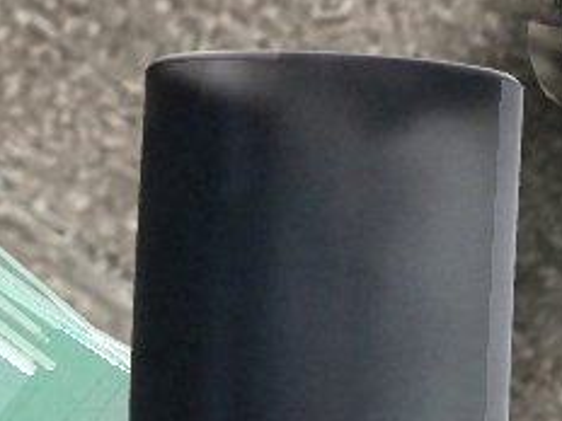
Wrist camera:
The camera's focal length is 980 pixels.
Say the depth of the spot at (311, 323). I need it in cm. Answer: Around 8.2 cm.
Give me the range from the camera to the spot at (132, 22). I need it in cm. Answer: Roughly 21.9 cm.
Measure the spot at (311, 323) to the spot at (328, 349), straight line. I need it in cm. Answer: I get 0.3 cm.
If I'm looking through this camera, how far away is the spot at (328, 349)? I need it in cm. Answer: That's 8.2 cm.
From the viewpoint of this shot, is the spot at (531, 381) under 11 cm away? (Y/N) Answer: N
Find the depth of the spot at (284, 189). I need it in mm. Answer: 82 mm from the camera.
